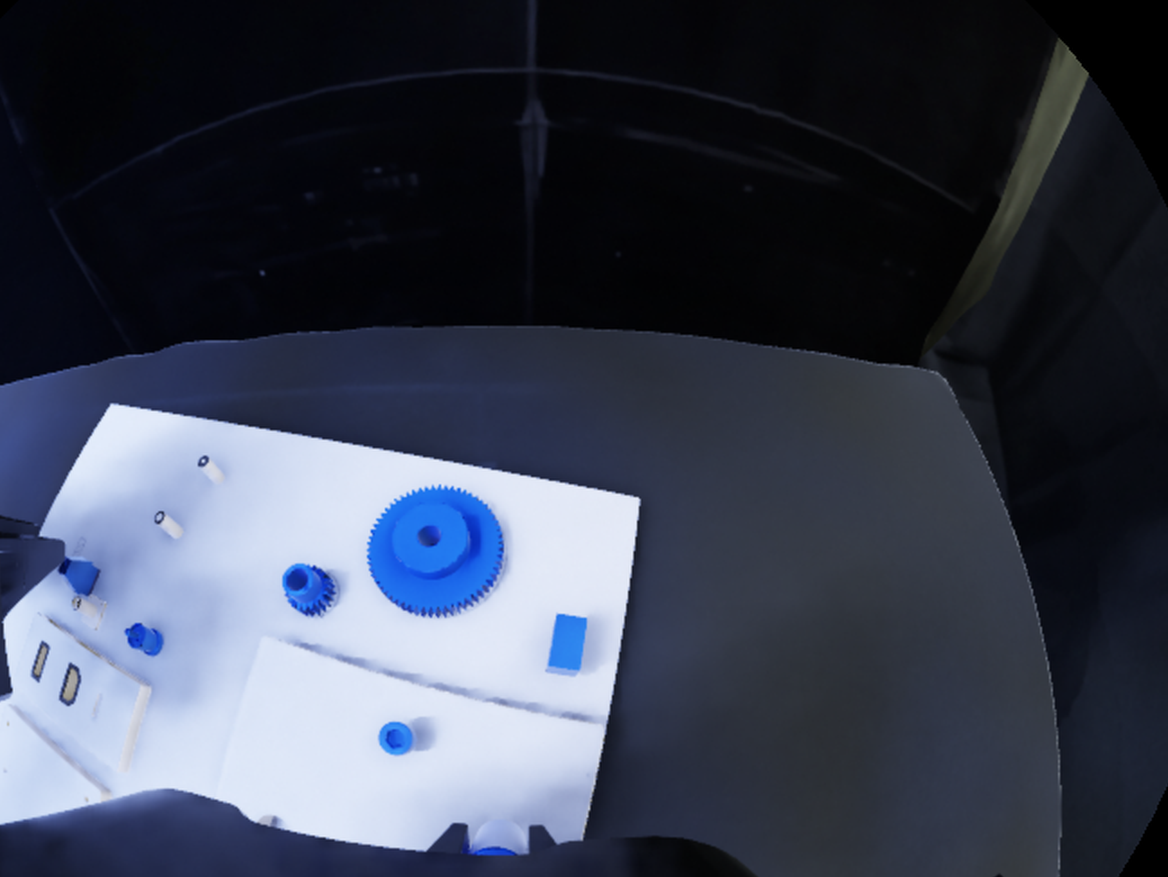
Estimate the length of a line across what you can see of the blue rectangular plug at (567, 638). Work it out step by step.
Physical span ≈ 2.3 cm
Edge pixels: (562, 675), (571, 615)
Apparent span = √((571 − 562)² + (675 − 615)²) = 61 px
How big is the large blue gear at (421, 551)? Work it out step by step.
Physical span ≈ 6.2 cm
Edge pixels: (367, 551), (503, 551)
Apparent span = 503 − 367 = 136 px
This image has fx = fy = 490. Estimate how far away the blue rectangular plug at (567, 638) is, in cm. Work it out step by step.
Depth = focal length × physical span ÷ apparent span = 490 × 2.3 ÷ 61 = 18.5 cm
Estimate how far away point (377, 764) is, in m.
0.164
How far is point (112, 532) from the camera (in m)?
0.225
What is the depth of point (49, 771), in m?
0.143
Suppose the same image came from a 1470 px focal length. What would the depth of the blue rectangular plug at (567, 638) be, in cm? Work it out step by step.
Depth = focal length × physical span ÷ apparent span = 1470 × 2.3 ÷ 61 = 55.4 cm
